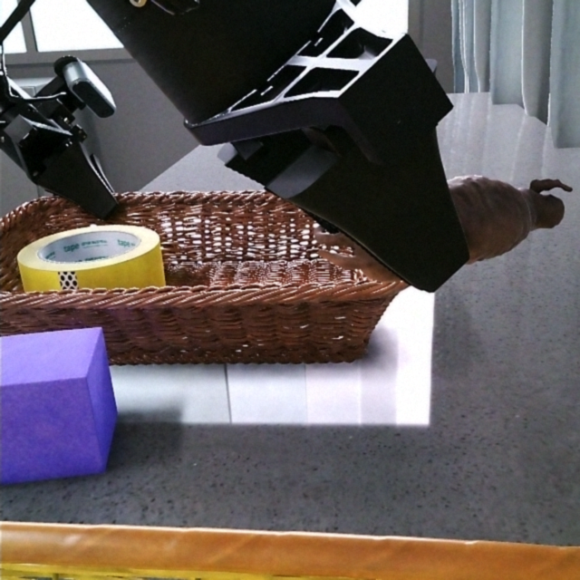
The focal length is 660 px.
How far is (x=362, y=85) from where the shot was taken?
0.424 ft

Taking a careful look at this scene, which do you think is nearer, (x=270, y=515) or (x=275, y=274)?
(x=270, y=515)

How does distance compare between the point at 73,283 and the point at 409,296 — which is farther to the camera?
the point at 409,296

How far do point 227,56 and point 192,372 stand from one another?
0.305 meters

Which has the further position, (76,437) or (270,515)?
(76,437)

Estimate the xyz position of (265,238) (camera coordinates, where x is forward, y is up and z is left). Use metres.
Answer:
(0.607, 0.047, 0.022)

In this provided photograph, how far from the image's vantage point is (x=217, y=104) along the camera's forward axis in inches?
7.15

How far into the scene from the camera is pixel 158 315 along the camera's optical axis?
422 mm

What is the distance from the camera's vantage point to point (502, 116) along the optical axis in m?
1.388

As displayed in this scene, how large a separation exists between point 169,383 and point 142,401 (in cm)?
2.4

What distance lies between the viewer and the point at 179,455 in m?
0.363

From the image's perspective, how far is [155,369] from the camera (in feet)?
1.491

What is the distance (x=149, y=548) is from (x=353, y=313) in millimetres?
244

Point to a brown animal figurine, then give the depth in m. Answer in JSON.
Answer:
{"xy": [495, 202], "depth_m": 0.225}

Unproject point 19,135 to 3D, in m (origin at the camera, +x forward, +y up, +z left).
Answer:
(0.556, 0.131, 0.229)

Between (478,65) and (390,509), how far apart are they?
6.314ft

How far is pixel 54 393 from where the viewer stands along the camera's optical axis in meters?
0.330

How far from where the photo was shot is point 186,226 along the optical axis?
613 millimetres
